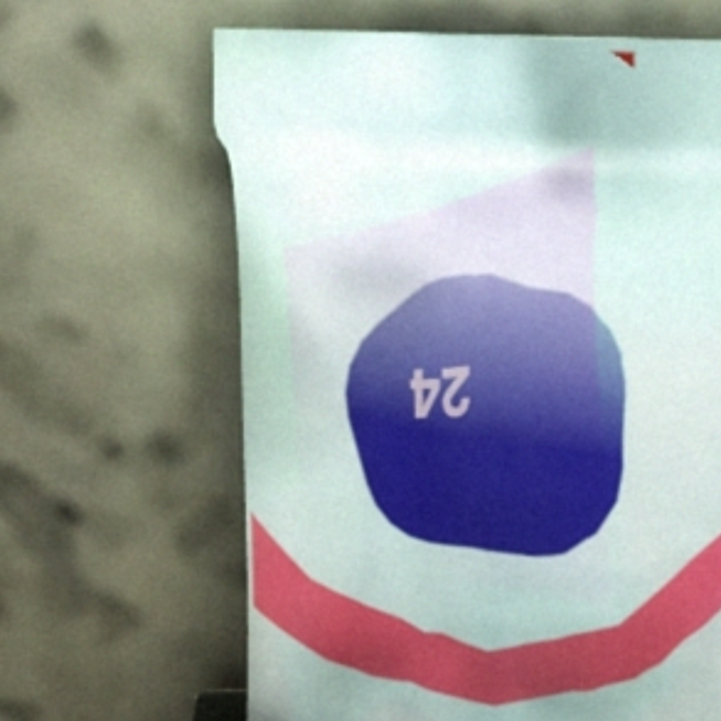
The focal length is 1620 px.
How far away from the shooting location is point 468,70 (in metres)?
0.091

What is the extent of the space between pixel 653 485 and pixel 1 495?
0.045 meters

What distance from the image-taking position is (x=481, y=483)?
0.323 ft

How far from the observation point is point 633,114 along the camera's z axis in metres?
0.091

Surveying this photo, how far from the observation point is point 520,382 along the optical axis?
9.6cm

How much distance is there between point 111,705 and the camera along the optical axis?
0.401 ft

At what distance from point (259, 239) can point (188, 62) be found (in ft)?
0.040

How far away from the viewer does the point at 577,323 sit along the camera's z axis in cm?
9.5

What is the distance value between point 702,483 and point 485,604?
15 mm

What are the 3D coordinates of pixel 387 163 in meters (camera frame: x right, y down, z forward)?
(0.002, -0.011, 0.093)

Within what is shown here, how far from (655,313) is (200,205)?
0.029 metres

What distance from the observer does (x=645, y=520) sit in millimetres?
99

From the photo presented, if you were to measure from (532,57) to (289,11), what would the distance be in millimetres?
16

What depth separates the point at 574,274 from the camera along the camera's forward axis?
3.69 inches

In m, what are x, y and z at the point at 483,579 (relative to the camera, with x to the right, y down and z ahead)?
(0.008, 0.013, 0.101)

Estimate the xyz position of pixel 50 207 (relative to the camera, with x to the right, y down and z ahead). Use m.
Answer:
(-0.020, -0.010, 0.102)

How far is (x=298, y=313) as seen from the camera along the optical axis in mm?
96
